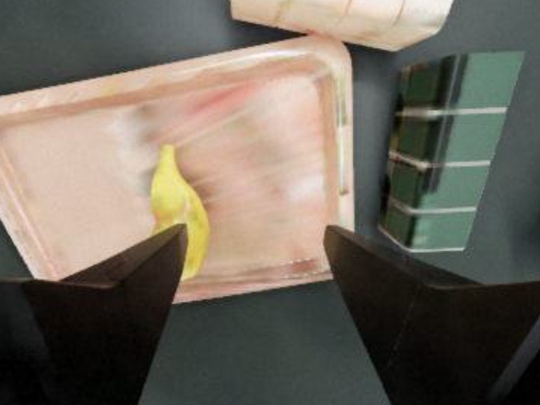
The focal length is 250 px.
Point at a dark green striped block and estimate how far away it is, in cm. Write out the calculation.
Pixel: (439, 126)
Edge pixels: (406, 250), (465, 54)
Apparent span = √((465 - 406)² + (250 - 54)²) = 205 px
Real span ≈ 9.6 cm
Depth = focal length × real span / apparent span = 250 × 9.6 / 205 = 11.7 cm
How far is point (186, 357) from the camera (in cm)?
21.5
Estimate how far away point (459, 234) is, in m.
0.136
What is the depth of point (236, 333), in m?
0.206
